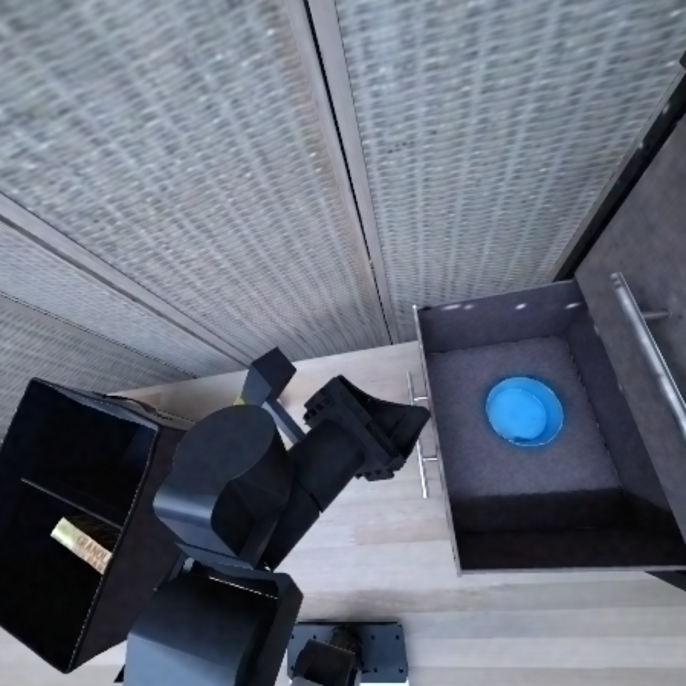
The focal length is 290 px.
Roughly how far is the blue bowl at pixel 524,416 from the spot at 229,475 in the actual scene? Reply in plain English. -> Just about 52.4 centimeters.
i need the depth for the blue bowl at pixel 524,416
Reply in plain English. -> It's about 49.7 centimeters away.
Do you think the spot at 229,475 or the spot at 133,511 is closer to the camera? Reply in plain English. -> The nearer one is the spot at 229,475.
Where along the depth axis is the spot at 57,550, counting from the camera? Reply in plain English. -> Its depth is about 65.8 centimeters.
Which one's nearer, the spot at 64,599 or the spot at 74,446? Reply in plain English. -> The spot at 64,599.
